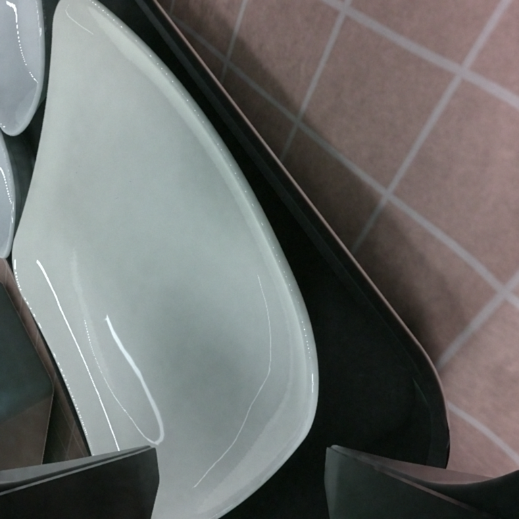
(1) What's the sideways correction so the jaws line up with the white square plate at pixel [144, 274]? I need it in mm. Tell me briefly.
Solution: For the white square plate: 57 millimeters to the left.
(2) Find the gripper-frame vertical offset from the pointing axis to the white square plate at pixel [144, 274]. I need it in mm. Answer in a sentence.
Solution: The up/down offset of the white square plate at pixel [144, 274] from the tool axis, in the end effector's frame, is 14 millimeters down.
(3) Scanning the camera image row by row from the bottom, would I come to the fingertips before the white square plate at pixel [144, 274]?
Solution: Yes.
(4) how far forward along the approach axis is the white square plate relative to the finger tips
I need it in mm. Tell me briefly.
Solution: Around 136 millimeters to go.
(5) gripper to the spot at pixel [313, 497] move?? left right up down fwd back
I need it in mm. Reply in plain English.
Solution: About 25 millimeters to the right, 64 millimeters down and 41 millimeters forward.
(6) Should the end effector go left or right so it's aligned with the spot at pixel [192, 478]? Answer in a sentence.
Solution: I'd say left.
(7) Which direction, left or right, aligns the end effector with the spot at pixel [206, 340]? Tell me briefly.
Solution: Left, as far as I can tell.
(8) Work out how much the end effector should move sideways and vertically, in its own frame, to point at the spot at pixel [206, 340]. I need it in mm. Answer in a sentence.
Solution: Aligning the claw with the spot at pixel [206, 340] in the gripper's frame takes 20 millimeters to the left and 28 millimeters down.
